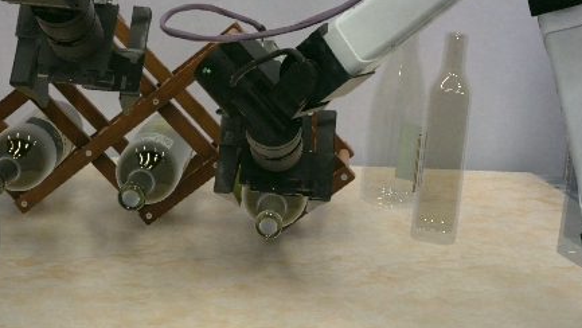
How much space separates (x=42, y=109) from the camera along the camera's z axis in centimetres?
137.1

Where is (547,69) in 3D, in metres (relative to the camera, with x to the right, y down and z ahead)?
(0.401, -0.148, 1.798)

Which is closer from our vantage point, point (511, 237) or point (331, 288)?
point (331, 288)

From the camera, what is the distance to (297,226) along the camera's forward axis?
144.3 cm

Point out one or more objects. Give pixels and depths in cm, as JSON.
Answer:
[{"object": "clear glass bottle", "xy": [452, 84], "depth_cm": 137.4}]

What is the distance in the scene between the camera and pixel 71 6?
104.4 centimetres

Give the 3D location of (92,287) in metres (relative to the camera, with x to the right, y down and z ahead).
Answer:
(-0.205, 0.127, 1.181)

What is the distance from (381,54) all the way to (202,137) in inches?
14.31

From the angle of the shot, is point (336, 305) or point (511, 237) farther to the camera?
point (511, 237)

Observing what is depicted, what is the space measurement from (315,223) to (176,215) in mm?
176

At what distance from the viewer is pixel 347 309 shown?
3.874ft

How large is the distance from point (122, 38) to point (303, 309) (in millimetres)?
473

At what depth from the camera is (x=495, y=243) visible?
144.3 cm

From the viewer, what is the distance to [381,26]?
3.471 feet

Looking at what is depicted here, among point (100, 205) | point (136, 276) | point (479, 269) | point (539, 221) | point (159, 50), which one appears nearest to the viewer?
point (136, 276)

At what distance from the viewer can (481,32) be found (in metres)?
1.765

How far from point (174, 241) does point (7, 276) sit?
0.223m

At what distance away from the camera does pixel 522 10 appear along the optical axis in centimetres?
176.6
